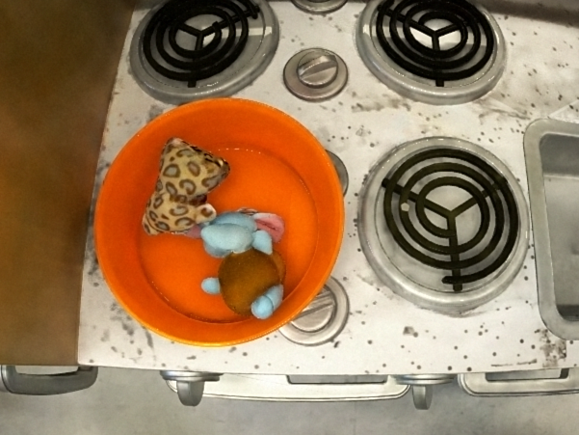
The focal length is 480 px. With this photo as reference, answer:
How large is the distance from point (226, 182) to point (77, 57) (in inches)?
6.16

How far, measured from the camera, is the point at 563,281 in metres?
0.386

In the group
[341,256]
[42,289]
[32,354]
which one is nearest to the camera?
[32,354]

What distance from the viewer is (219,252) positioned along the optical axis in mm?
306

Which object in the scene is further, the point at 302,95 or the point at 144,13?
the point at 144,13

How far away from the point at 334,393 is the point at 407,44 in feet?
1.071

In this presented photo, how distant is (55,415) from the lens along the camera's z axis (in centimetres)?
86.2

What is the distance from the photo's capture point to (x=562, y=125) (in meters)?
0.357

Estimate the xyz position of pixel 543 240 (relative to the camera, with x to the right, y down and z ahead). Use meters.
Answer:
(0.195, 0.014, 0.329)

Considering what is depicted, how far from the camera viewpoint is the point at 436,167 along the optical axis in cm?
33.5

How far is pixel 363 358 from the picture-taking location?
317 millimetres

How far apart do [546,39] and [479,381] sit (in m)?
0.344

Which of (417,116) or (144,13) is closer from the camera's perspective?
(417,116)

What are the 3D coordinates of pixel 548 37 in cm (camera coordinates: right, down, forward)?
(24.1, -18.1, 38.8)

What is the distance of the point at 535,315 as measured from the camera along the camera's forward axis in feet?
1.035

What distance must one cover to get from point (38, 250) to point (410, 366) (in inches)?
10.57

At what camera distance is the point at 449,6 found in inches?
15.01

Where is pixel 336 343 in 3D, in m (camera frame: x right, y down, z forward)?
(0.032, 0.088, 0.322)

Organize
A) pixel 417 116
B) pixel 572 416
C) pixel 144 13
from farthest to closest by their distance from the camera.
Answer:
pixel 572 416 → pixel 144 13 → pixel 417 116

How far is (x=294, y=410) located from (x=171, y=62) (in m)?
0.676

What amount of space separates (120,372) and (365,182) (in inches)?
29.03

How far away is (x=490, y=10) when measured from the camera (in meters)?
0.399
